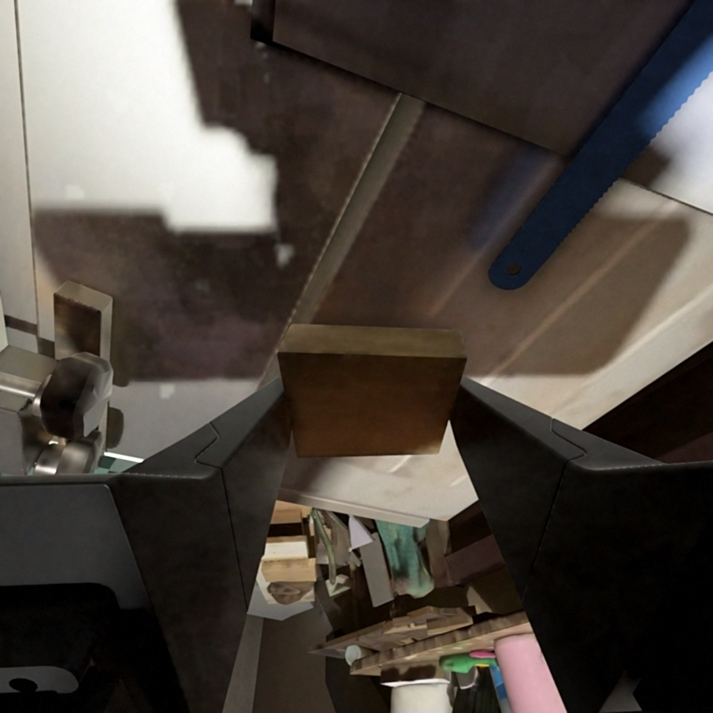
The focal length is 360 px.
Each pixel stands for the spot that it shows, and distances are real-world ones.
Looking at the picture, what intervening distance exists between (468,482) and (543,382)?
0.085 metres

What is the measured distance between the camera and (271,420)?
0.270 feet

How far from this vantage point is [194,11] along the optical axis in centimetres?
7.4

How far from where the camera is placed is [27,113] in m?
0.084

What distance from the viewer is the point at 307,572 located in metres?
1.214

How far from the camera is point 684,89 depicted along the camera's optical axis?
0.240 feet

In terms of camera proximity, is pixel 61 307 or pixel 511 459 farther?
pixel 61 307

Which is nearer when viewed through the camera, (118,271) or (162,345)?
(118,271)

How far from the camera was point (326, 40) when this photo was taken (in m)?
0.074

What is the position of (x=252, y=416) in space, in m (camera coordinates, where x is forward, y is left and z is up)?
(0.077, 0.022, -0.013)

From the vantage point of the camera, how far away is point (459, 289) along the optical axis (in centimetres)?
12.1

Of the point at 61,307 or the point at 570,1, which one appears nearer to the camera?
the point at 570,1

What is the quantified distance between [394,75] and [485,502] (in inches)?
3.91

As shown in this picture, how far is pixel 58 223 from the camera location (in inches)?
3.98

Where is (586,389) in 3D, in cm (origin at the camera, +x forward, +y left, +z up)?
(15.9, -10.2, -1.5)

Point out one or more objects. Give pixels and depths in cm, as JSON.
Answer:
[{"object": "small wood block", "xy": [320, 364], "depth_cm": 8.7}, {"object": "blue hacksaw blade", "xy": [587, 168], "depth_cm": 8.5}]

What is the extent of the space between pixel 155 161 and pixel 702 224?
159mm

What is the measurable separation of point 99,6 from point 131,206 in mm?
41
